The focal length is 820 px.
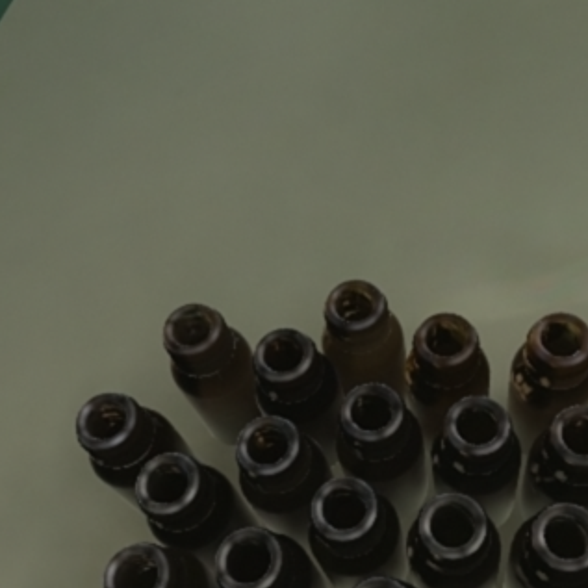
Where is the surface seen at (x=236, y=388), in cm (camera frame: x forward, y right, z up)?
(23.2, -1.6, -2.7)

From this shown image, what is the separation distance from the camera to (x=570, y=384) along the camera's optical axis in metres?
0.204

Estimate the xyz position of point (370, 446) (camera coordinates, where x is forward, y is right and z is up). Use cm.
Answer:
(19.7, 1.8, -3.7)

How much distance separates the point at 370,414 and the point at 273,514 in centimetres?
3.6

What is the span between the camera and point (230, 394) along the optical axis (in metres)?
0.232

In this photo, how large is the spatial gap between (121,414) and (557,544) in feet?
0.382

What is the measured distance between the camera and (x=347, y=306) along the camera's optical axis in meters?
0.227

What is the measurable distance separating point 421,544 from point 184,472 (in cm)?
6.3

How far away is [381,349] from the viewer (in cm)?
22.4

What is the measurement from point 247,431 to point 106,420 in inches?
1.67

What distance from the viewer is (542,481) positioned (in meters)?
0.198

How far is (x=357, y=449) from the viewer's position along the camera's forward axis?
0.670 ft

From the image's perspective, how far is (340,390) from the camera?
0.750ft

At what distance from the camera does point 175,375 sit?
23.3 centimetres

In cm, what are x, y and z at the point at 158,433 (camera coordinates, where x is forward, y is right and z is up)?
(22.3, -3.6, -3.8)

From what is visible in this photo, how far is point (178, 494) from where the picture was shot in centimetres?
21.1
